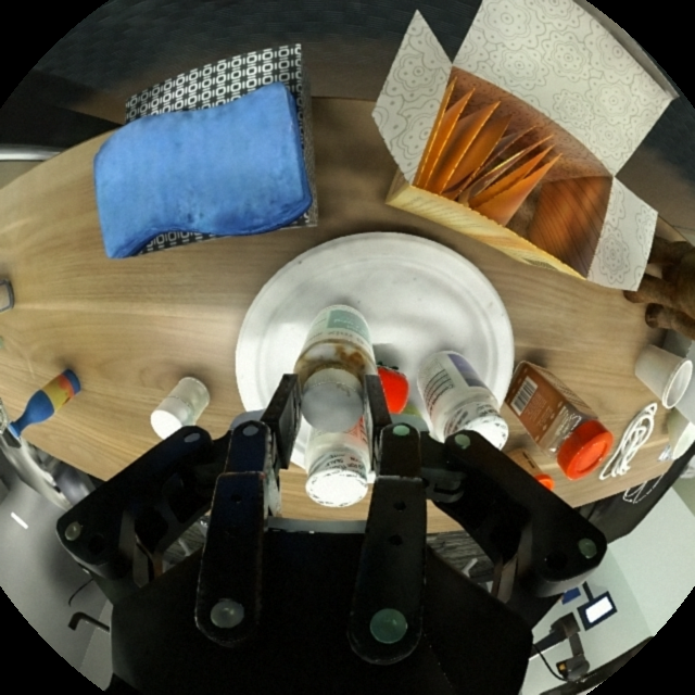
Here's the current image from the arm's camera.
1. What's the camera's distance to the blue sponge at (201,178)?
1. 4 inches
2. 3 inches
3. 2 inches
1. 4 inches
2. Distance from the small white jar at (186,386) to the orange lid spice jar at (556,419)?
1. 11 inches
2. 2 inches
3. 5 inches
1. 11 inches
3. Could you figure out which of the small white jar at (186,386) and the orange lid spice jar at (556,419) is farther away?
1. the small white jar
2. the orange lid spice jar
1. the small white jar
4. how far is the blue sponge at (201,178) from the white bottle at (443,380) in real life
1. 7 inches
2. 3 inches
1. 7 inches
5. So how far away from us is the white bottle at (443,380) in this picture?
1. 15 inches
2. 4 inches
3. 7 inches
3. 7 inches
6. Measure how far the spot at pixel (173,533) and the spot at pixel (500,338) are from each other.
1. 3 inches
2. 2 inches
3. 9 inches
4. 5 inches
3. 9 inches
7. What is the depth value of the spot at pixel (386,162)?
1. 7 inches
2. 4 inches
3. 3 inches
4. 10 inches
1. 7 inches
